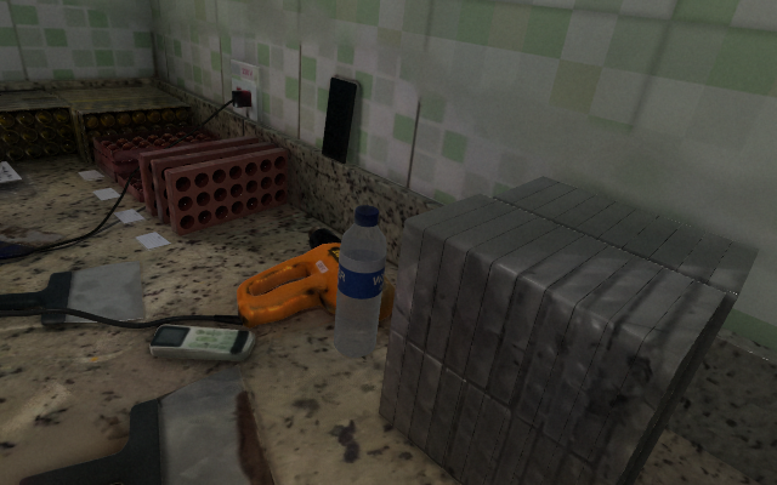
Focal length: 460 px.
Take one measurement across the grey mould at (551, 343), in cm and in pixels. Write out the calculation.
Real size ≈ 21.9 cm
Opposite edges: (494, 450), (603, 250)
Size in the image = √((603 - 494)² + (450 - 250)²) = 228 px
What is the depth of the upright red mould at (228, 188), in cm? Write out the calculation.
Real size ≈ 13.7 cm
Opposite edges: (223, 158), (234, 219)
Size in the image = √((234 - 223)² + (219 - 158)²) = 62 px
Distance from the camera = focal length · real size / size in the image = 460 · 13.7 / 62 = 101.6 cm
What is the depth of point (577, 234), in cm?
46.6
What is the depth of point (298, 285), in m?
0.743
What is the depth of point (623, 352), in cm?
33.5
